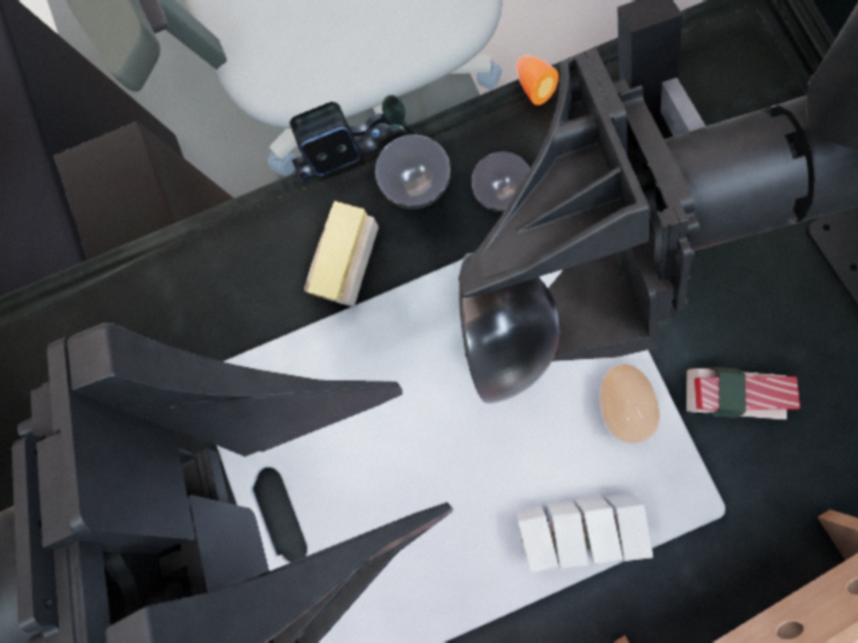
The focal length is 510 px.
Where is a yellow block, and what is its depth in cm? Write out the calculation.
Position in the image: (334, 273)
Edges: (322, 297), (351, 205)
Size in the image = √((351 − 322)² + (297 − 205)²) = 96 px
Actual size ≈ 7.9 cm
Distance from the camera = focal length × actual size / size in the image = 510 × 7.9 / 96 = 42.0 cm
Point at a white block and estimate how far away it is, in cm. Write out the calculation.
Position in the image: (570, 544)
Edges: (521, 540), (647, 524)
Size in the image = √((647 − 521)² + (540 − 524)²) = 127 px
Actual size ≈ 9.1 cm
Distance from the camera = focal length × actual size / size in the image = 510 × 9.1 / 127 = 36.5 cm
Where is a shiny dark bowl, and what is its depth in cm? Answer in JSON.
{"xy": [504, 362], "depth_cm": 21.8}
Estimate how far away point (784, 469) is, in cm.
40.9
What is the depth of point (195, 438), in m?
0.429
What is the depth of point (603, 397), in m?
0.387
